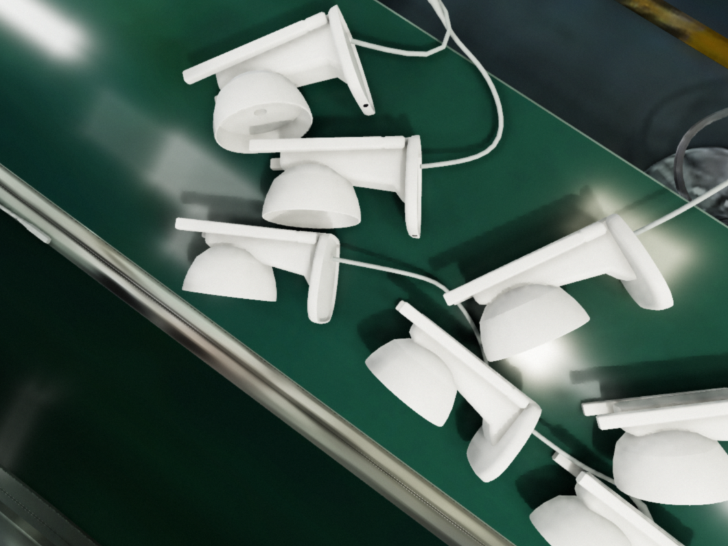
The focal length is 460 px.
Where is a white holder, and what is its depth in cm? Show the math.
Position in the image: (644, 463)
Endpoints: (668, 393), (681, 505)
Span in pixels = sqrt((681 - 668)**2 + (505 - 393)**2) = 113 px
Physical span ~ 9.0 cm
Distance = focal length * physical span / span in pixels = 460 * 9.0 / 113 = 36.6 cm
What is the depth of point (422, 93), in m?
0.42
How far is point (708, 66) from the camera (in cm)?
106.5
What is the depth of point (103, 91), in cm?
49.3
